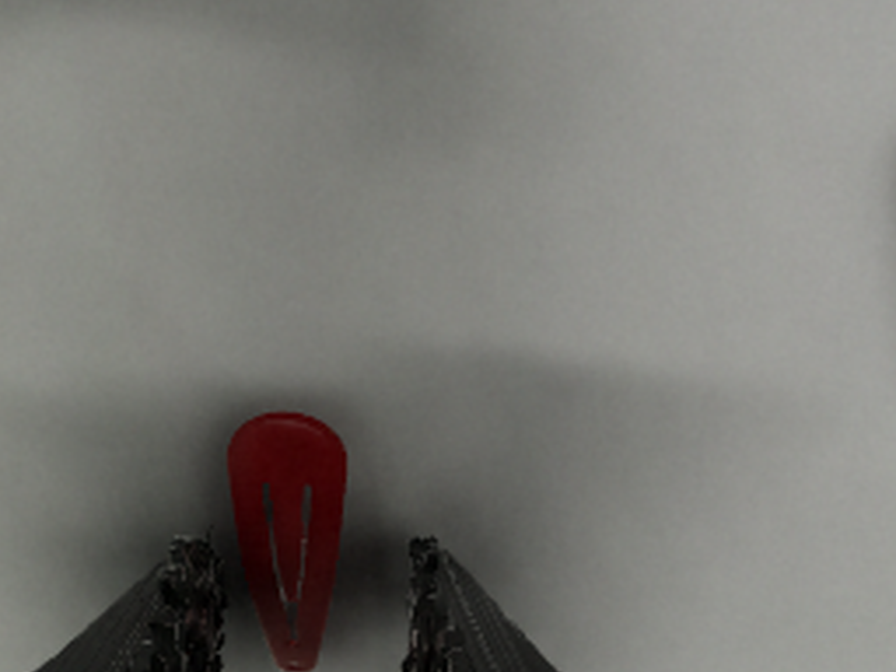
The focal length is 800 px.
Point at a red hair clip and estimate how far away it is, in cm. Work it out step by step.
Pixel: (299, 460)
Opposite edges: (238, 544), (338, 544)
Apparent span = 338 − 238 = 100 px
Physical span ≈ 1.1 cm
Depth = focal length × physical span / apparent span = 800 × 1.1 / 100 = 8.8 cm
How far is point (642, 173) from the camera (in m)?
0.07
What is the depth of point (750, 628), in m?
0.10
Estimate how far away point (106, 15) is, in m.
0.07
